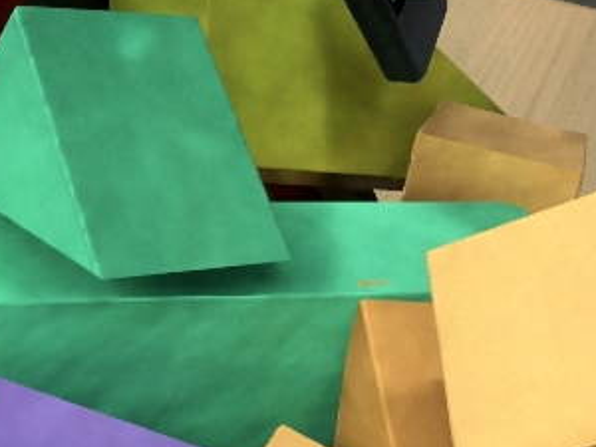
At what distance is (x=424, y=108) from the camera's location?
0.270 meters

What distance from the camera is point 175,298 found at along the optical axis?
7.15 inches

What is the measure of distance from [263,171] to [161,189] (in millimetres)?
68

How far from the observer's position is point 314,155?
0.796 feet

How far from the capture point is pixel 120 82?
0.601ft

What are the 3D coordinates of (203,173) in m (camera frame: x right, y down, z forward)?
(-0.016, -0.008, 0.182)

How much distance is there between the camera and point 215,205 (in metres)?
0.180

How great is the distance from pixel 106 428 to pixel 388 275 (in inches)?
2.71

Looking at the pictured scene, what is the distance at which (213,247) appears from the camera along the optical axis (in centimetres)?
17.5

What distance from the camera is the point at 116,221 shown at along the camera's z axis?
0.168 metres

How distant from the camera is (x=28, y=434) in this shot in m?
0.145

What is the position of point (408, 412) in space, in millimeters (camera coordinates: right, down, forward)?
(19, 32, 185)

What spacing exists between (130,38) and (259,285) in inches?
1.94

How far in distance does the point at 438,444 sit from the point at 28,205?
0.260 feet

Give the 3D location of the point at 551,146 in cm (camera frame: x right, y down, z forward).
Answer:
(5.8, -1.8, 24.8)

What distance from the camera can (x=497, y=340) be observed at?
6.09 inches
